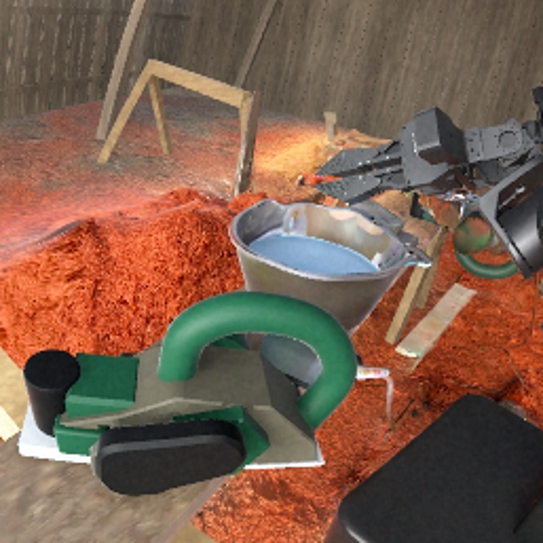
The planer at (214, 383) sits 38.4cm from the camera.
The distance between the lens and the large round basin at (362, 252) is 72.4cm.
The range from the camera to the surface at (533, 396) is 150.1cm.
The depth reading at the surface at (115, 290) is 117.5cm.
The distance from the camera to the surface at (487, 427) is 102.9cm.
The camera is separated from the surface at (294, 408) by 42.1cm.
